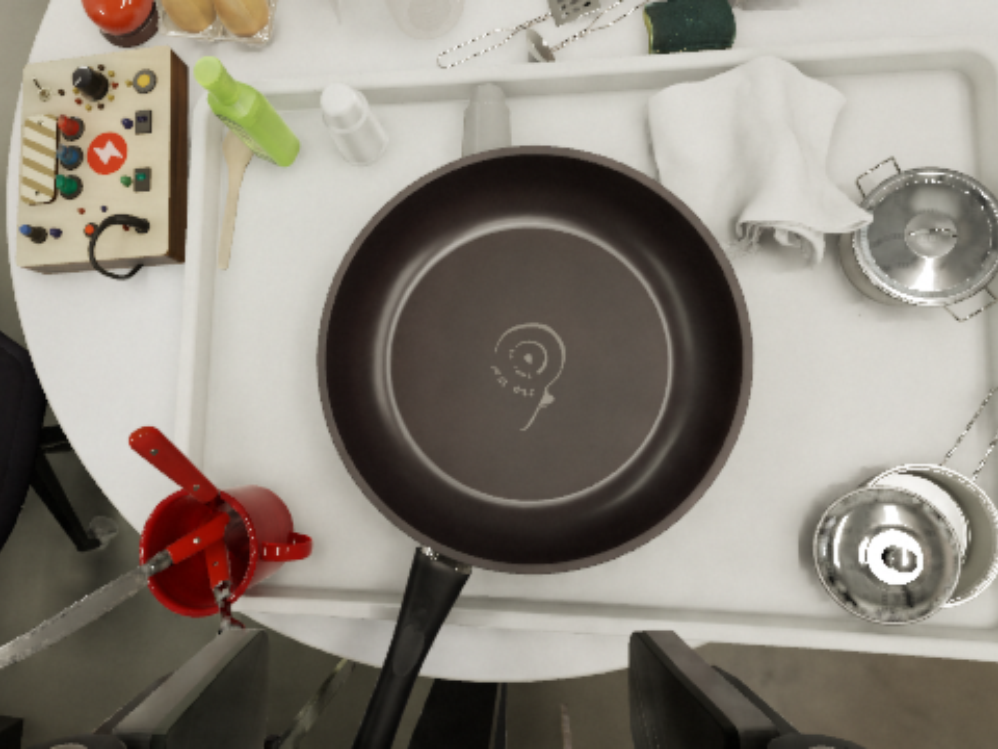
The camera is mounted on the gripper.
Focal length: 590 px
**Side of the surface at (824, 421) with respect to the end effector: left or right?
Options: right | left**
right

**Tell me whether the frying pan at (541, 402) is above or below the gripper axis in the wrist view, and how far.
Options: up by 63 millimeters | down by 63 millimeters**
up by 63 millimeters

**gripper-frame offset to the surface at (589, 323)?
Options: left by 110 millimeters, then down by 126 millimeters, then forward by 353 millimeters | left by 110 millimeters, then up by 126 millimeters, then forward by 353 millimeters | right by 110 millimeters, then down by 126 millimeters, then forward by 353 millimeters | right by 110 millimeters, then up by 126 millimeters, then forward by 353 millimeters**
right by 110 millimeters, then up by 126 millimeters, then forward by 353 millimeters

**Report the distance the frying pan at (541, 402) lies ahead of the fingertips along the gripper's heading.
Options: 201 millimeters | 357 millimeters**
357 millimeters

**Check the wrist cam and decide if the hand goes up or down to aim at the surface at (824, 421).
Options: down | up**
up

